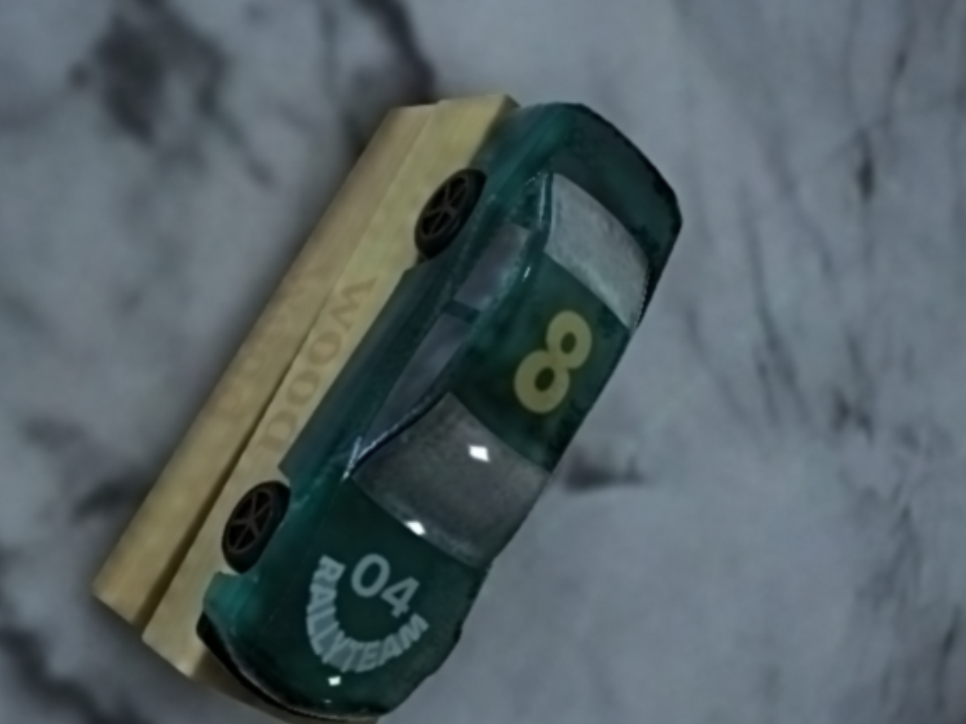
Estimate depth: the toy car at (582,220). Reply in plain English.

The depth is 14.3 cm.

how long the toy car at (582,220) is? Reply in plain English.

It comes to about 7.2 cm.

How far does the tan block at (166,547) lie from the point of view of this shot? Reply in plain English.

Roughly 15.5 cm from the viewpoint.

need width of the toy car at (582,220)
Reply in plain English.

2.5 cm

